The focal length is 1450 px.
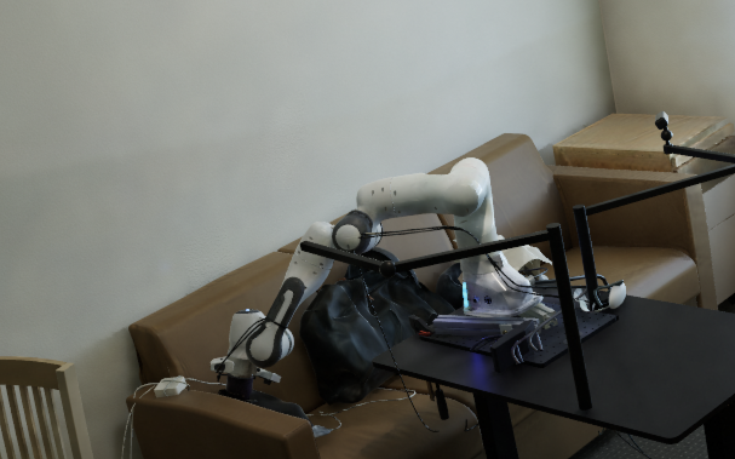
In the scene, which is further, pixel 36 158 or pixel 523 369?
pixel 36 158

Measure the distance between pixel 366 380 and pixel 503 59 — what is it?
152.8cm

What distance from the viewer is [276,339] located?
390.0cm

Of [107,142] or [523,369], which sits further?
[107,142]

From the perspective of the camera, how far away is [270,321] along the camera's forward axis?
12.809 feet

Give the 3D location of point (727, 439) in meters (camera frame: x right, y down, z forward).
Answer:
(0.864, 0.503, 3.480)

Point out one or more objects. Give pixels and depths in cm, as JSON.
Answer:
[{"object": "wooden seat", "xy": [12, 374], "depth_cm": 365.9}, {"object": "white power adapter", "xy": [172, 383], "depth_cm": 412.9}]

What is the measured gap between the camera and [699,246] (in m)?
4.974

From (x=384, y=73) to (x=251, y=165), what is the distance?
2.145 ft

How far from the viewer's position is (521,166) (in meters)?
5.188

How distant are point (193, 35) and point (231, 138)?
345 millimetres

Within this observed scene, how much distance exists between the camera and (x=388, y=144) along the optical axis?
495.2cm

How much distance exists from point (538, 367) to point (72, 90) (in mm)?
1513

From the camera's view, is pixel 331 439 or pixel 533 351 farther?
pixel 331 439

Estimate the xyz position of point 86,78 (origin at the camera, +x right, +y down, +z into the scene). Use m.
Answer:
(-0.793, -0.427, 4.085)

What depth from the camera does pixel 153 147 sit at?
4266 millimetres

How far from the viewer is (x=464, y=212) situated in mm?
3749

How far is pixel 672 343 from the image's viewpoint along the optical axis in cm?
362.8
